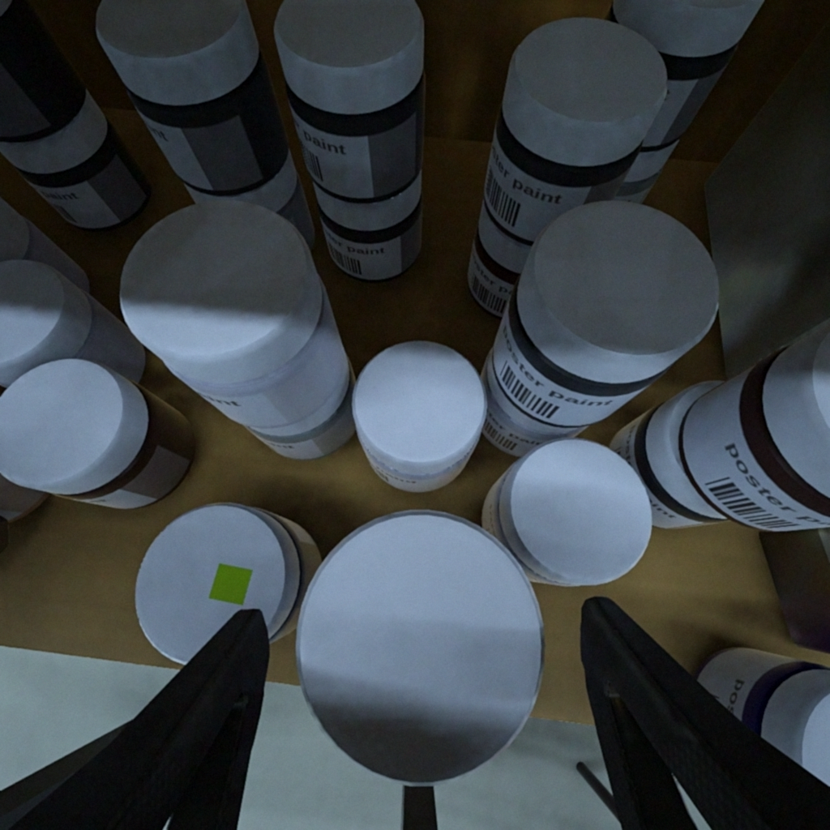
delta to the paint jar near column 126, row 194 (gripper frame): left: 145mm, up: 75mm, forward: 192mm
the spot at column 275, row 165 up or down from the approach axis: up
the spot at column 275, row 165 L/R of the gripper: left
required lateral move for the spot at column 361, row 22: left
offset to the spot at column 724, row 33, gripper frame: right: 101mm, up: 125mm, forward: 122mm
